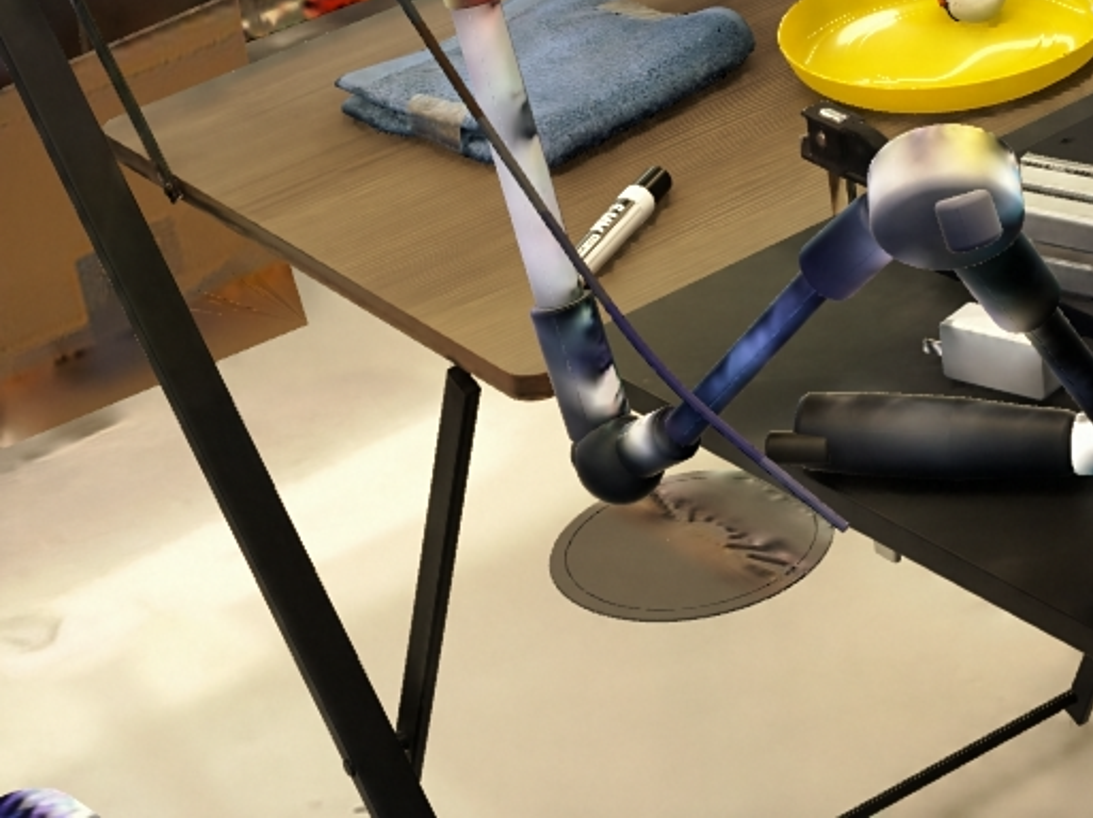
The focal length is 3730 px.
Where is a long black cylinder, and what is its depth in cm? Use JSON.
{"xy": [1066, 439], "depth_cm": 152.2}
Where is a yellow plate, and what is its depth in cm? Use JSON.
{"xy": [1066, 15], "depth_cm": 203.0}
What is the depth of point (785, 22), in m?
2.033
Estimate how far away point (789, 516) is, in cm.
298.3
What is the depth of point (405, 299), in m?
1.850
